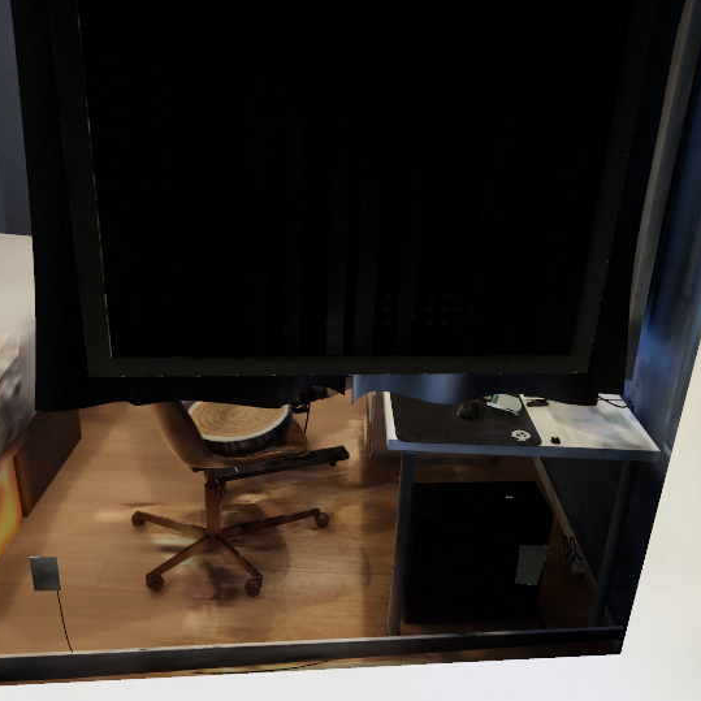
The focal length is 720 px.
(1) What's the camera's distance to the brown chair at pixel 163,412?
Solution: about 2.2 metres
(2) Can you tell me whether the point at 596,571 or the point at 233,285 is closer to the camera?
Solution: the point at 233,285
(3) The point at 665,246 and the point at 247,210: which of them is farther from the lens?
Solution: the point at 665,246
